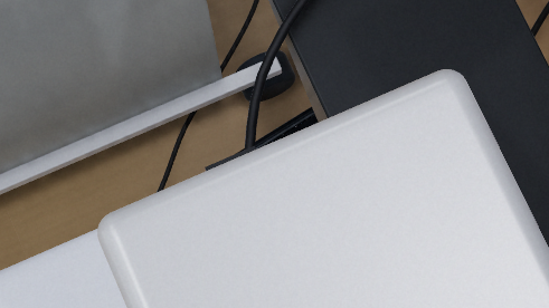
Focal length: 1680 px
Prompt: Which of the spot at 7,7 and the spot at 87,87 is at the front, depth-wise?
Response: The spot at 7,7

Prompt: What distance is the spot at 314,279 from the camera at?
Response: 58.8 centimetres

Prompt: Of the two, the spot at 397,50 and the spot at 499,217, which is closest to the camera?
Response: The spot at 499,217

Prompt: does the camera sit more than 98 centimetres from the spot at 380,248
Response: No

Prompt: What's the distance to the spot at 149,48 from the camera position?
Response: 168.7 centimetres

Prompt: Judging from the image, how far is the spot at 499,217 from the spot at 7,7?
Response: 91.5 centimetres

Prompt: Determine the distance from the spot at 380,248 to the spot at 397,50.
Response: 52.2 centimetres

